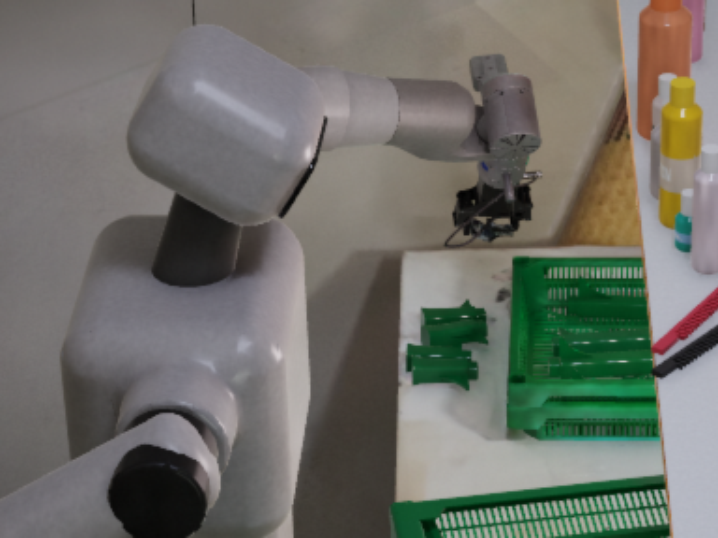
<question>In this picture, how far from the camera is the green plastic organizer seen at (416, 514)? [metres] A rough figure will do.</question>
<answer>2.3</answer>
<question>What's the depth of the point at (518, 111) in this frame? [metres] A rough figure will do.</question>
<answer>3.1</answer>
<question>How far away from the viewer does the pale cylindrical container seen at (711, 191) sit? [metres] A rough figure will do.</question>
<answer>2.3</answer>
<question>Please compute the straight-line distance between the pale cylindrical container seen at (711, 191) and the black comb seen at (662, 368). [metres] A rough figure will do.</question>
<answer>0.2</answer>
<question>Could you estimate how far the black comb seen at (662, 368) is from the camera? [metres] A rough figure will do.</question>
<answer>2.2</answer>
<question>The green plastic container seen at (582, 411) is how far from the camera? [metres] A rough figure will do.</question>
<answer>3.0</answer>
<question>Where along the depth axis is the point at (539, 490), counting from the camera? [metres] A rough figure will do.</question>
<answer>2.3</answer>
